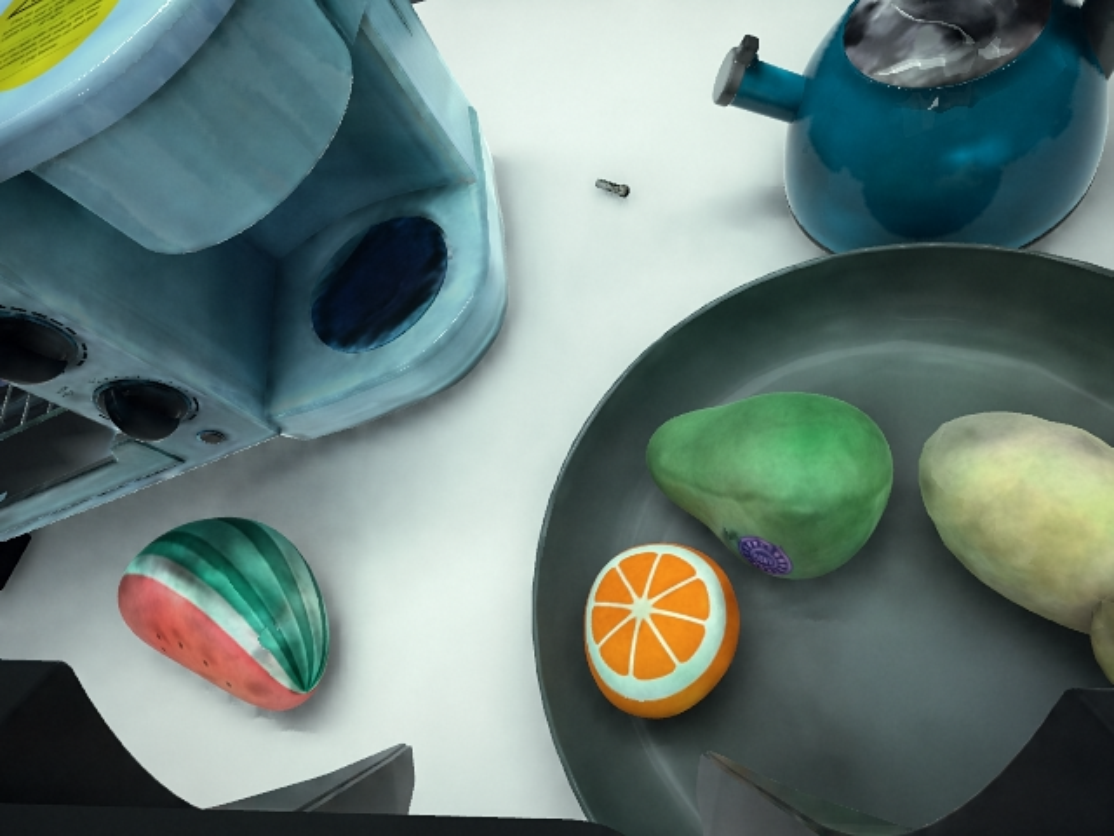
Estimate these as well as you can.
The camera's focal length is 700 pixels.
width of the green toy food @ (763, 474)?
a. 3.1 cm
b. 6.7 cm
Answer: b
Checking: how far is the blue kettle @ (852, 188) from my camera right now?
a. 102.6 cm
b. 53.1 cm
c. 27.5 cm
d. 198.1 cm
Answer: c
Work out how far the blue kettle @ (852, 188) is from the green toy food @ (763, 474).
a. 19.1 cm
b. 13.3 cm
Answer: b
